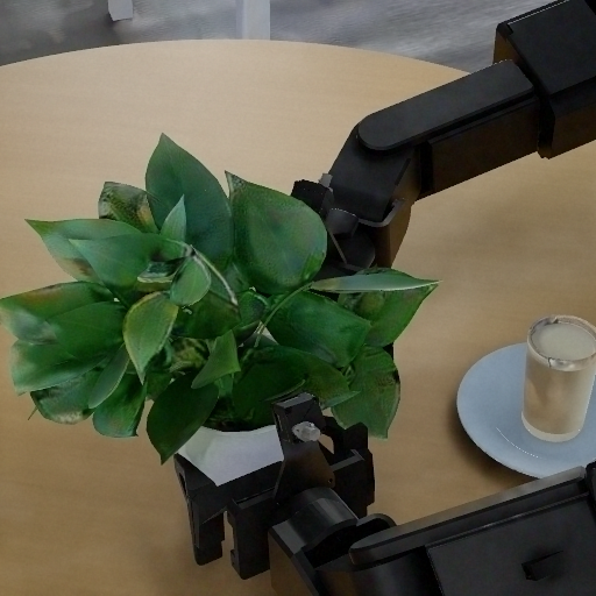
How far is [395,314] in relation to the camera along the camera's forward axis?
3.309 ft

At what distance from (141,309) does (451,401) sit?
389 mm

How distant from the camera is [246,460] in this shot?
0.987 metres

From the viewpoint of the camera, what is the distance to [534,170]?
55.05 inches

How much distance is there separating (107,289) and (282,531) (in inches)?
7.81

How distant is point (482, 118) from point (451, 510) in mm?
406

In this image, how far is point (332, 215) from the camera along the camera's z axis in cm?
110.4

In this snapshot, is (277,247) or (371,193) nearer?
(277,247)

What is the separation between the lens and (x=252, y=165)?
1405mm

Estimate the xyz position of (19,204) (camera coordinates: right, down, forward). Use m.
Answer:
(-0.264, -0.089, 1.354)

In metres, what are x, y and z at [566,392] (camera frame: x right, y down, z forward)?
(0.199, 0.071, 1.061)

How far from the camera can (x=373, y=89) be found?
1.519 metres

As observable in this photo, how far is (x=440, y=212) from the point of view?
1.343 meters

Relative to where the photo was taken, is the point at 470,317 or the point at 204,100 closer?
the point at 470,317

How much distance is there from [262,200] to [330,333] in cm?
10.1

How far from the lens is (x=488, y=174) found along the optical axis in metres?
1.394

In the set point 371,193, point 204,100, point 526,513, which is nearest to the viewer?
point 526,513
